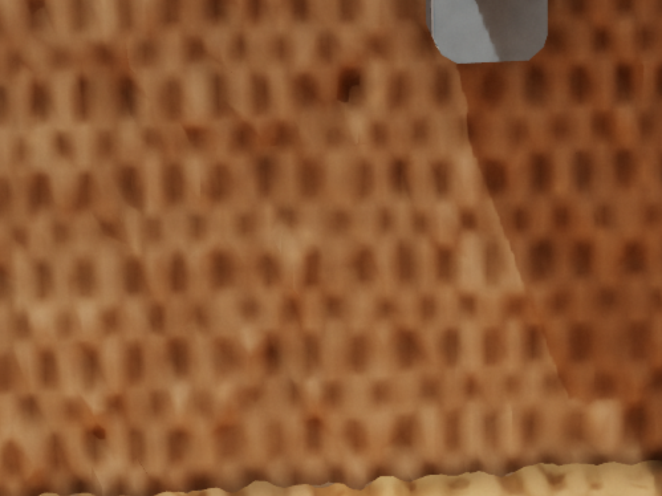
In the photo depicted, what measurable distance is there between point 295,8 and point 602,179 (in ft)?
0.198

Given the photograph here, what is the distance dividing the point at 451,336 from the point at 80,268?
6.3 centimetres

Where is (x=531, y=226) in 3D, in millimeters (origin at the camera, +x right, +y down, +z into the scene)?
(33, -4, 835)

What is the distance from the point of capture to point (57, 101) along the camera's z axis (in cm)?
81.6

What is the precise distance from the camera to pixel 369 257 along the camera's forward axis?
83.5 cm

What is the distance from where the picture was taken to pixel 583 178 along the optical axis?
32.78 inches

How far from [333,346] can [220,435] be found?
2.5 centimetres

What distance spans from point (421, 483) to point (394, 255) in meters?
0.043

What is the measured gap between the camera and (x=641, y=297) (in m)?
0.843

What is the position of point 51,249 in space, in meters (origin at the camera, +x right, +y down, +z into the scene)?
(-0.046, 0.000, 0.829)

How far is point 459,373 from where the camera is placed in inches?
33.36

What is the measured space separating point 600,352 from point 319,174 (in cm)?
5.9

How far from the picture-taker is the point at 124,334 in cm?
83.7

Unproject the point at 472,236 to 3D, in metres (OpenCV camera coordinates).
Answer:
(0.023, -0.002, 0.835)

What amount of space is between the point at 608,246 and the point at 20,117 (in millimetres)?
100

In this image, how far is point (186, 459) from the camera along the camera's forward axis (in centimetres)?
85.0

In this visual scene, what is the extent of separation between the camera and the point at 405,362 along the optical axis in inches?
33.30

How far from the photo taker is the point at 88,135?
81.9 cm
